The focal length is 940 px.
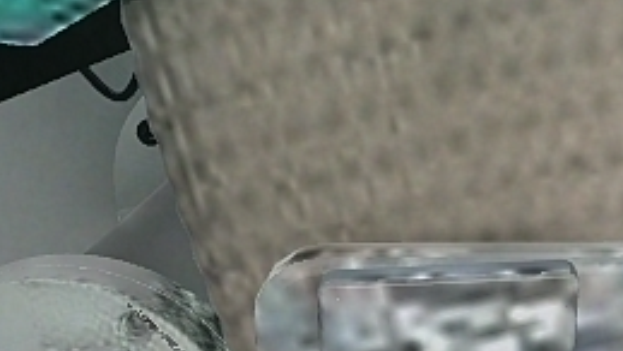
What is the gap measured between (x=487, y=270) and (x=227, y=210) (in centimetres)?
9.2

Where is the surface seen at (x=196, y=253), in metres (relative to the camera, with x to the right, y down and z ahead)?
(-0.025, 0.018, 0.216)

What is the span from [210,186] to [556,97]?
77 millimetres

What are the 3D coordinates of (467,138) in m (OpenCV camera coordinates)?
(0.033, -0.008, 0.198)

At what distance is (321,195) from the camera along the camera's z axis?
0.677ft

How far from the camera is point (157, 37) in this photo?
0.203m

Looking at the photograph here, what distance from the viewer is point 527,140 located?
196 mm

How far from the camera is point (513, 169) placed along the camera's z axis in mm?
198

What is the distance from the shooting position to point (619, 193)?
0.195 metres

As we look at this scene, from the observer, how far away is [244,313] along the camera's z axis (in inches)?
8.52

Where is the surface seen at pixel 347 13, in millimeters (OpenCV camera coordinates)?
(8, -33, 195)

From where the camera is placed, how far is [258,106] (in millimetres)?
203

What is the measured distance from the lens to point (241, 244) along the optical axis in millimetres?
212

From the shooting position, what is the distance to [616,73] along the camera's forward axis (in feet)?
0.620
